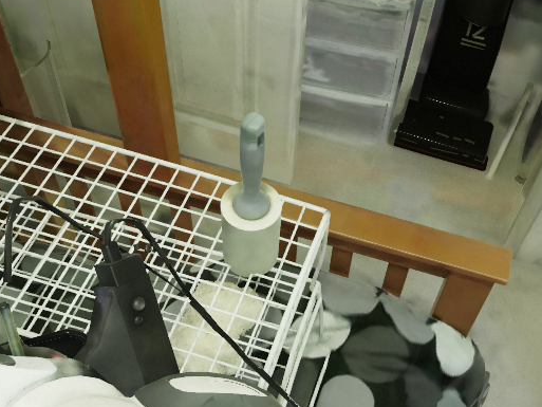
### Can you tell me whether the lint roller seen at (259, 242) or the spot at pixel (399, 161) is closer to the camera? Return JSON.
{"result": "lint roller seen at (259, 242)"}

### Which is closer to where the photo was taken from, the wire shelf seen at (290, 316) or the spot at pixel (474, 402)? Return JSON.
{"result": "wire shelf seen at (290, 316)"}

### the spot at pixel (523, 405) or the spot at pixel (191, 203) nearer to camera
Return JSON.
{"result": "spot at pixel (191, 203)"}

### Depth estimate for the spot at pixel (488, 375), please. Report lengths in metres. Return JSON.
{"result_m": 1.25}

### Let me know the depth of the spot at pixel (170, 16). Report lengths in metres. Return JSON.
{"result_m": 1.95}

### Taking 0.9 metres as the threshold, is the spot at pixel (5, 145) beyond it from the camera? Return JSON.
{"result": true}

